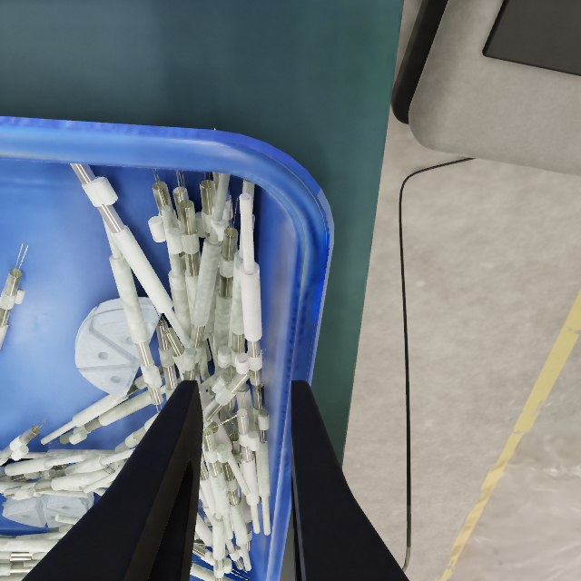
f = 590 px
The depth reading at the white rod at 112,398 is 8.0 inches.
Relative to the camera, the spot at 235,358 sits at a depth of 6.4 inches.
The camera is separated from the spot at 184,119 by 5.5 inches.
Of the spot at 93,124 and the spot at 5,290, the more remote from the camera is the spot at 5,290.
